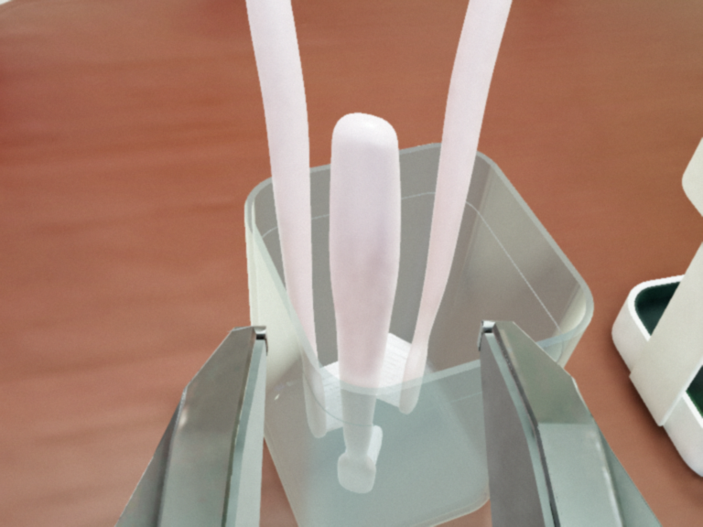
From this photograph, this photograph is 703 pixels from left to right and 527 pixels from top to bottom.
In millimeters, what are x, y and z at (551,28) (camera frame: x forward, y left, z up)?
(484, -114, 134)

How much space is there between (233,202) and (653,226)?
0.187m

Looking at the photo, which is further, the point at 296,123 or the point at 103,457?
the point at 103,457

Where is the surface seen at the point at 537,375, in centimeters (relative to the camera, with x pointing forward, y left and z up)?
(11.0, -2.4, -1.5)

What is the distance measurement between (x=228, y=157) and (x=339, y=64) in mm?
94

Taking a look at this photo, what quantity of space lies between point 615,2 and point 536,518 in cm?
47.7

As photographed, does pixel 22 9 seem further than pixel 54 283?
Yes

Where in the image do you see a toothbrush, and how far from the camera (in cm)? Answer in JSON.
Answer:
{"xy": [367, 267], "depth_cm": 14.1}

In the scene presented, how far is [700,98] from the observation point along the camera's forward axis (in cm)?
45.1

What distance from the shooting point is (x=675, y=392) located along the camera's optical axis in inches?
11.58

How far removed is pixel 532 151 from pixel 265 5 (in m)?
0.243

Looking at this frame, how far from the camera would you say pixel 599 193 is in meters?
0.392

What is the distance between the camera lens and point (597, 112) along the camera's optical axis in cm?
43.4

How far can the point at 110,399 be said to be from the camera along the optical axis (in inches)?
11.61

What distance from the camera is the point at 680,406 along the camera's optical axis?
29.6cm

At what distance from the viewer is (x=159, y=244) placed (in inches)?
13.60

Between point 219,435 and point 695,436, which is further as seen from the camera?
point 695,436

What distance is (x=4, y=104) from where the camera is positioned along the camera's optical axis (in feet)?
1.297
